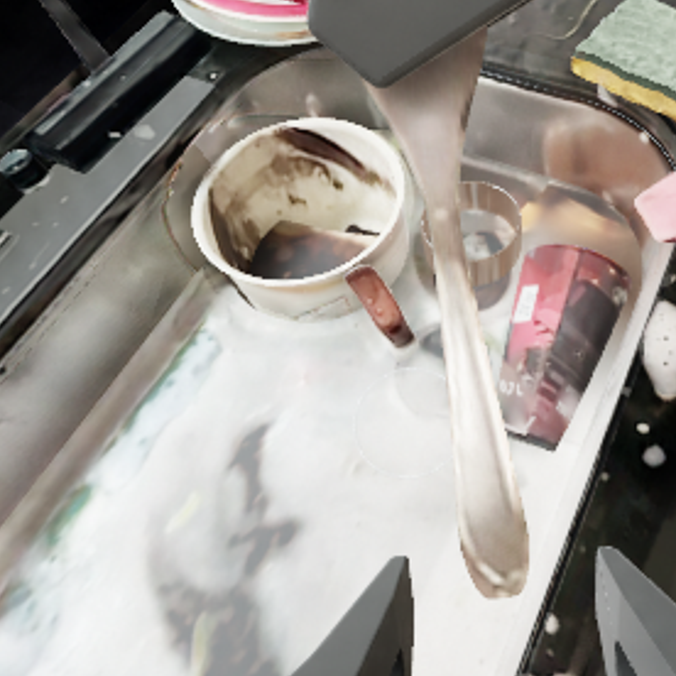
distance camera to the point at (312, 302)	44 centimetres.
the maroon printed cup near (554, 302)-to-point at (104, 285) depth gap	6 centimetres.
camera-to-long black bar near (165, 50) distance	46 centimetres.
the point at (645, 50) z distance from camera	35 centimetres.
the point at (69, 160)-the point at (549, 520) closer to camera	The point at (549, 520).
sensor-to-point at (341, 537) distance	38 centimetres.
